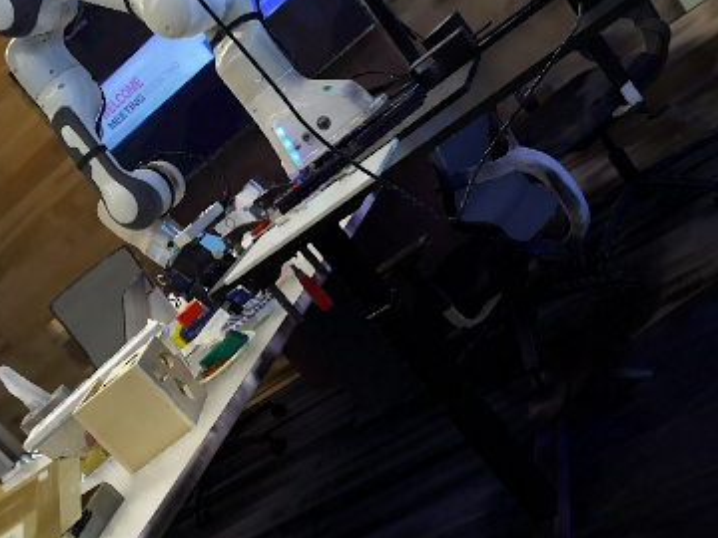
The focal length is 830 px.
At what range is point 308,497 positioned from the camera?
2.75m

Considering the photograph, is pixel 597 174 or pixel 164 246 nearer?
pixel 164 246

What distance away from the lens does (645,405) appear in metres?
1.92

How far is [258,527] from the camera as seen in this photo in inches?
111.16

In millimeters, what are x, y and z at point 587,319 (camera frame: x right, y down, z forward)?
(682, 152, 2458)

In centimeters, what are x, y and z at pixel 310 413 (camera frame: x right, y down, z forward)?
(-20.3, 60.0, 341.7)

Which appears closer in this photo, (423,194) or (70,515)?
(70,515)

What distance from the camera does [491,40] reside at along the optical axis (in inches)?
61.77

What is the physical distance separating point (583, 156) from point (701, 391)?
153.4 cm

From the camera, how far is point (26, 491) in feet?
4.04

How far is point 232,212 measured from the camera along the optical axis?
9.981 ft

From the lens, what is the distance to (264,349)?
1.46 meters

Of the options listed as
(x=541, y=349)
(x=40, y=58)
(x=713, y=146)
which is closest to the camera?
(x=40, y=58)

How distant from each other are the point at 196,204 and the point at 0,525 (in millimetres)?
2169

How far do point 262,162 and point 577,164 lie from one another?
3.983ft

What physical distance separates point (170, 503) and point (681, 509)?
0.99 m

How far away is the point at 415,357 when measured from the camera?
1.58 metres
